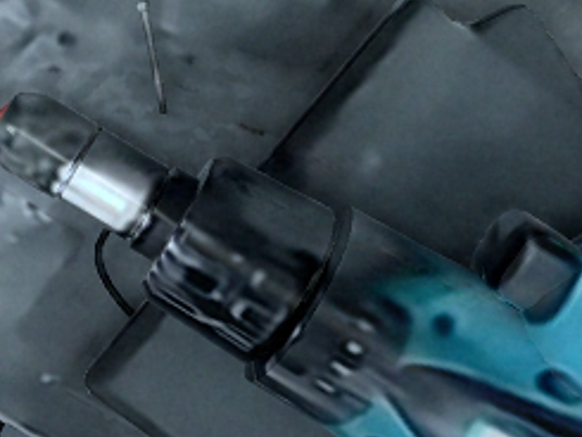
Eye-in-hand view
Query: between the teal cordless drill near [457, 412] and the surface at [488, 176] which is further from camera
Format: JSON
Result: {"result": "surface at [488, 176]"}
Query: Camera distance of the surface at [89, 243]? I need it in cm. Round it. Format: JSON
Result: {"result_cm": 33}
Query: Which is farther from the spot the photo was taken from, the surface at [293, 283] or the surface at [578, 3]? Format: JSON
Result: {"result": "surface at [578, 3]"}
Query: How distant is the surface at [293, 283] from the teal cordless drill near [457, 412]? I need it in cm. Round it. Format: JSON
Result: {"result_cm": 6}
Query: distance the surface at [89, 243] and the surface at [274, 10]
I need it in cm. Round it. Format: JSON
Result: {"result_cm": 10}
Query: how far away is the surface at [283, 70] from the camera in this shot
I need it in cm. Round it. Format: JSON
Result: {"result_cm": 32}
